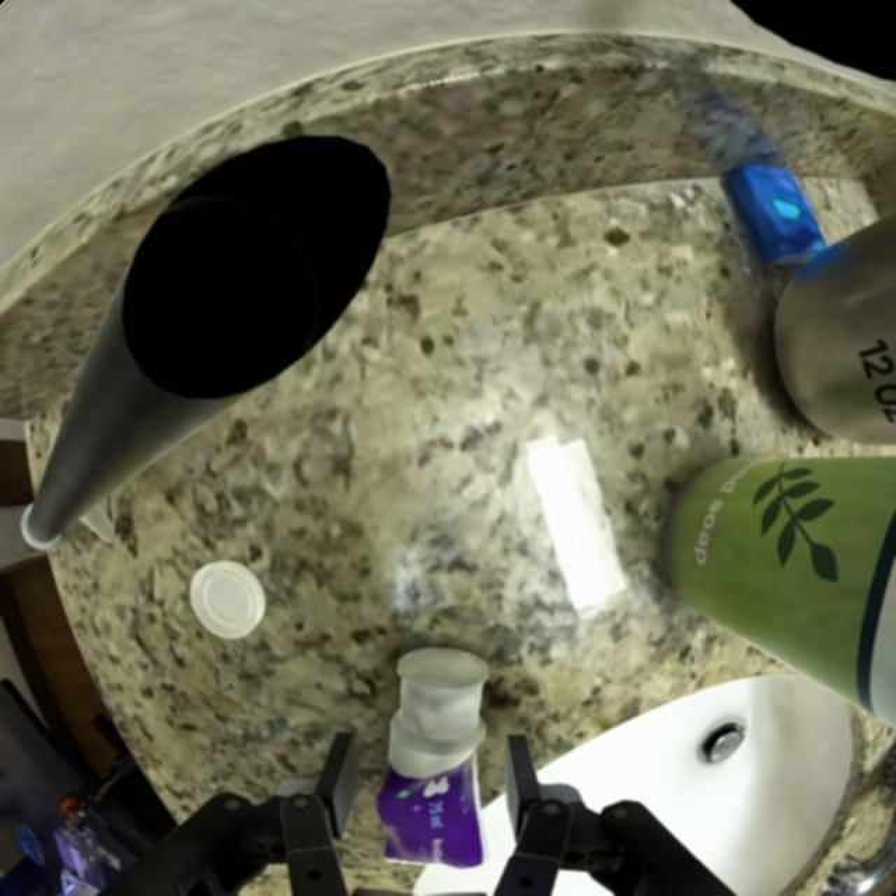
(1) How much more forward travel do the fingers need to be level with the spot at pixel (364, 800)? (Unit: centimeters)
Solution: 2.0 centimeters
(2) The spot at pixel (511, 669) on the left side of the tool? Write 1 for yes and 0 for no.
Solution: 0
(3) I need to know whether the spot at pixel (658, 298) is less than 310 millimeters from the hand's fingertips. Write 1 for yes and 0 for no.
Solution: 1
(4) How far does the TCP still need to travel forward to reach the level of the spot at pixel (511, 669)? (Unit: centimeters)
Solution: 1.9 centimeters
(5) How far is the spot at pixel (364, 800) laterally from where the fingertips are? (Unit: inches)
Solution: Left by 1.3 inches
